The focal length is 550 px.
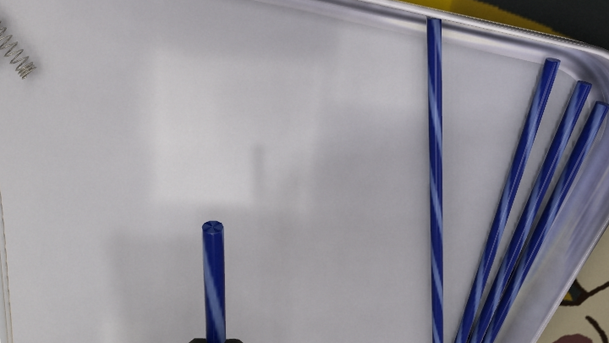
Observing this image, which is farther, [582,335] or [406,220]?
[582,335]

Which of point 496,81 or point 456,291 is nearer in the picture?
point 496,81

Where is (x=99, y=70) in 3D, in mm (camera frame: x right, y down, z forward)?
(-48, -24, 122)

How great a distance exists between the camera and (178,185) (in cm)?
13.8

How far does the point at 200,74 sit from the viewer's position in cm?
12.4

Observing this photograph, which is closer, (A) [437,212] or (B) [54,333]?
(A) [437,212]

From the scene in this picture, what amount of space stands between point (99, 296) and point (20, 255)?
25mm

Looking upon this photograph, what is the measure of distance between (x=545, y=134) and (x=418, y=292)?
2.12 inches

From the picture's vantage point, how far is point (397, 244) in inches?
5.88

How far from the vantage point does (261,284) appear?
0.507 feet

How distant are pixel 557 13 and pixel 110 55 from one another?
0.100m

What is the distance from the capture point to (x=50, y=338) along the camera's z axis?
6.39 inches

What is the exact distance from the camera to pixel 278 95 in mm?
127

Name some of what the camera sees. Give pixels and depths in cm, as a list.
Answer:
- blue ink refill (515, 279): 15.3 cm

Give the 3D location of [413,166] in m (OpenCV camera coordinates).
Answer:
(0.026, -0.001, 0.138)

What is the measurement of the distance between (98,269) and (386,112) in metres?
0.090

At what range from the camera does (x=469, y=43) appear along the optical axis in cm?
12.4

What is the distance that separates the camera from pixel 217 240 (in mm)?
73
